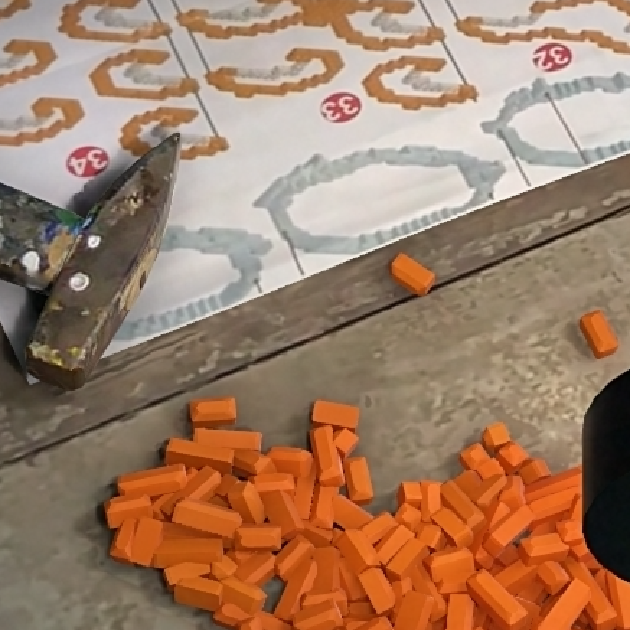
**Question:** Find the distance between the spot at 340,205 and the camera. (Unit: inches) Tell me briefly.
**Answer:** Its depth is about 28.4 in.

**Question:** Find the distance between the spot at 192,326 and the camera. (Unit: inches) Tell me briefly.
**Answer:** Its depth is about 27.7 in.

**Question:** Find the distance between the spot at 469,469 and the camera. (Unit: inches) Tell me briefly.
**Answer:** Its depth is about 26.8 in.

